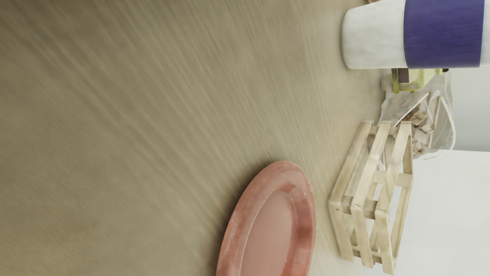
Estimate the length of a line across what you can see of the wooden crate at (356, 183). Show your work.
Real size ~ 18.1 cm
Edges: (356, 256), (384, 120)
Apparent size = sqrt((384 - 356)**2 + (256 - 120)**2) = 139 px
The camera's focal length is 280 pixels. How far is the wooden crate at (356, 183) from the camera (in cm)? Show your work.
Distance from the camera = focal length * real size / apparent size = 280 * 18.1 / 139 = 36.5 cm
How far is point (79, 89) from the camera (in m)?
0.104
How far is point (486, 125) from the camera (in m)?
0.648
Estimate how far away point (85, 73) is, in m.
0.106
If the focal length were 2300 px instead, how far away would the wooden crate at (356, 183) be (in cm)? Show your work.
Distance from the camera = focal length * real size / apparent size = 2300 * 18.1 / 139 = 299.5 cm
